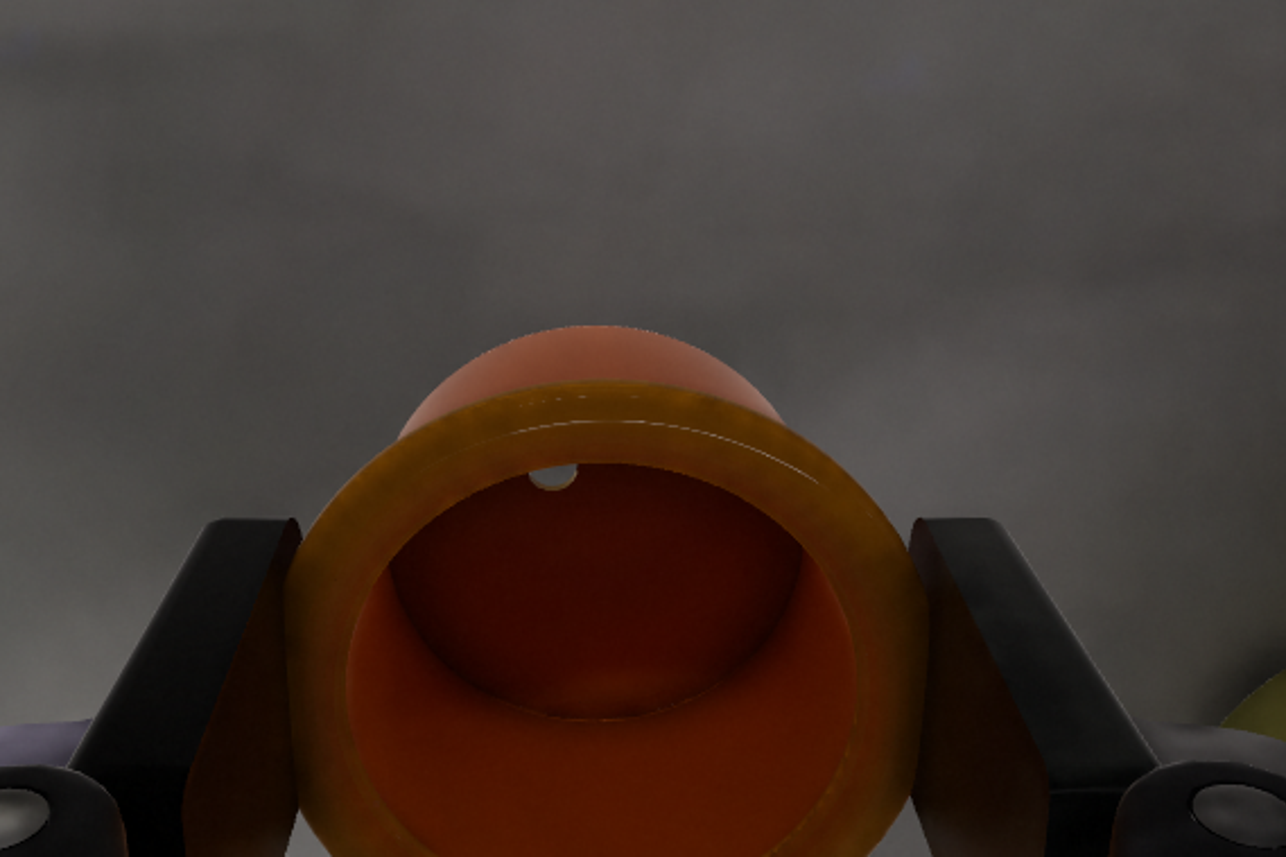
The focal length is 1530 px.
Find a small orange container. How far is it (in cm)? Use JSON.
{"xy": [606, 717], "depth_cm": 14.9}
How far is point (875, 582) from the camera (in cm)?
11.1
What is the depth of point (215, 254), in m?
0.201
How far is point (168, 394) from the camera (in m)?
0.208
